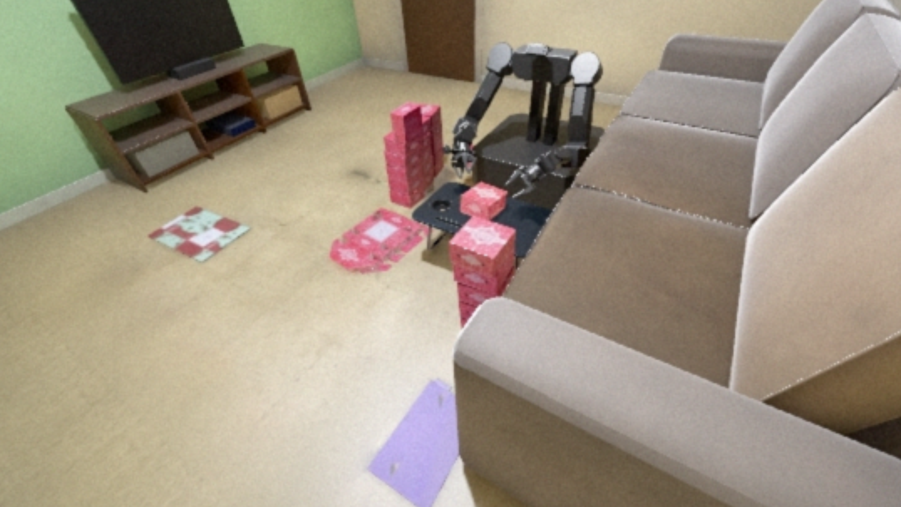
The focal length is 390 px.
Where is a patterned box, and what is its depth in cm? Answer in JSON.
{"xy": [468, 251], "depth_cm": 106.3}
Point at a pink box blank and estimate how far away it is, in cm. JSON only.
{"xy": [380, 231], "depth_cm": 197.2}
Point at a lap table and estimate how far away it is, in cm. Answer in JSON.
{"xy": [432, 204], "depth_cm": 174.4}
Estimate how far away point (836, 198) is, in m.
0.725
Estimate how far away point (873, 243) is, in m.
0.585
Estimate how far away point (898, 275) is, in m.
0.527
